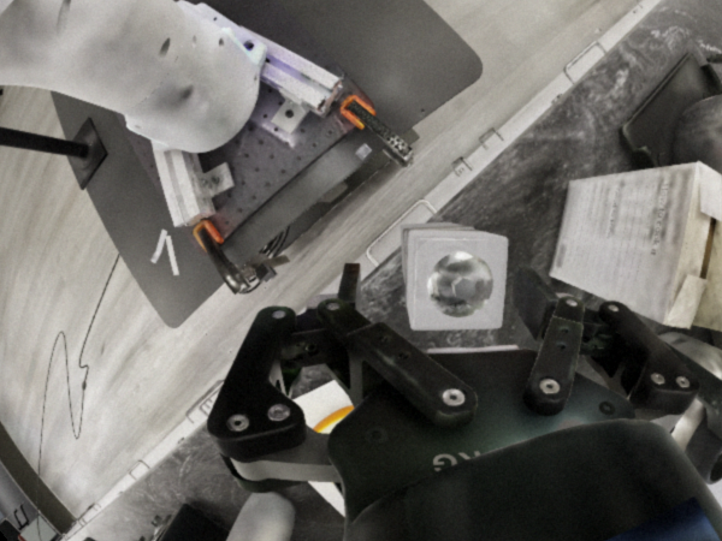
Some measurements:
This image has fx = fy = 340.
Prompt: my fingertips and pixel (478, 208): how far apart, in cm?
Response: 14.5 cm

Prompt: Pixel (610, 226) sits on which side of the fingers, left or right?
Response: right

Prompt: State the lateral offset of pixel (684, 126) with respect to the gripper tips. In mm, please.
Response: right 310 mm

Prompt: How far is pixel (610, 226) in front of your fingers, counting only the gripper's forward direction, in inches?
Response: 1.8 in

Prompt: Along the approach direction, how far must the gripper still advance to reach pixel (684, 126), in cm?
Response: 12.2 cm

